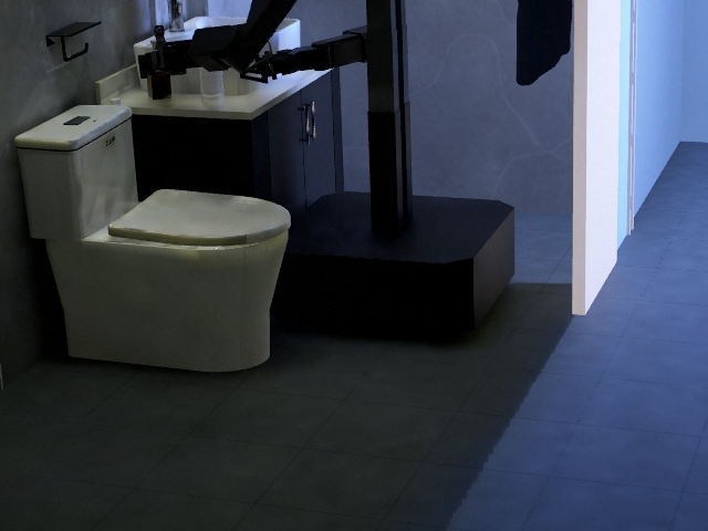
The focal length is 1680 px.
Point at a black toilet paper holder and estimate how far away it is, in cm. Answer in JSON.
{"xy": [72, 32], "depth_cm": 452.7}
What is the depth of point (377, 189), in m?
4.738
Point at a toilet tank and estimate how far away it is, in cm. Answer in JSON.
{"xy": [93, 190], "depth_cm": 442.5}
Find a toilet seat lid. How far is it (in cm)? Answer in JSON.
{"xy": [191, 226], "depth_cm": 437.8}
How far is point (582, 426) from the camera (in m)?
4.064
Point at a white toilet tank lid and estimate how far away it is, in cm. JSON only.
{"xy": [49, 136], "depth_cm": 436.4}
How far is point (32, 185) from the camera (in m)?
4.394
